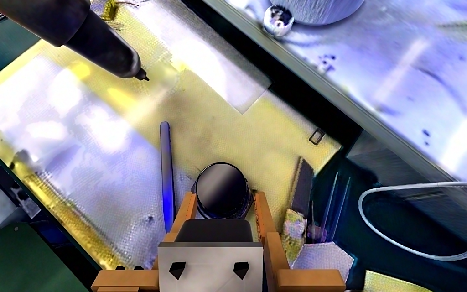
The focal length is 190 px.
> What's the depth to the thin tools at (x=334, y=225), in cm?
17.1 centimeters
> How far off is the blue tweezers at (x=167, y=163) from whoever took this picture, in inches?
7.0 inches
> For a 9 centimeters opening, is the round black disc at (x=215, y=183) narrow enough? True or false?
True
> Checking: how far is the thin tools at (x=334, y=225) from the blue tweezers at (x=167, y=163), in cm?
16.3 centimeters
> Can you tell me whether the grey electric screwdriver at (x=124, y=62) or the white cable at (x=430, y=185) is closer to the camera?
The white cable
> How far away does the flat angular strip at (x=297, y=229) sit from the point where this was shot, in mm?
165 millimeters
